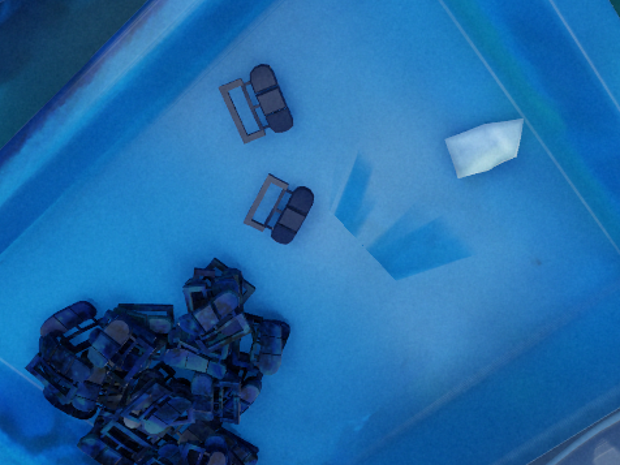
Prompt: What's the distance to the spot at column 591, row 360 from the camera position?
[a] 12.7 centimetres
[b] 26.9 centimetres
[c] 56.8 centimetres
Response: b

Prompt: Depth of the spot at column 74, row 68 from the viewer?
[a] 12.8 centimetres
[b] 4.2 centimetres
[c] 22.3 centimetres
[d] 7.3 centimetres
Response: c

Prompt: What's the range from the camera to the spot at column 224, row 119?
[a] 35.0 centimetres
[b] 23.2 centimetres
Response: b

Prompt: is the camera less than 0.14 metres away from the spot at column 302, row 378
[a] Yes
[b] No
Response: b

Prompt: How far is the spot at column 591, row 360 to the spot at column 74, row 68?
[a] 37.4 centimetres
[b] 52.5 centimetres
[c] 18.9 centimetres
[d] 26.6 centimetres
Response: d

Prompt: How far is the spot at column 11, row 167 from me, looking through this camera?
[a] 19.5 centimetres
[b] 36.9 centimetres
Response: a

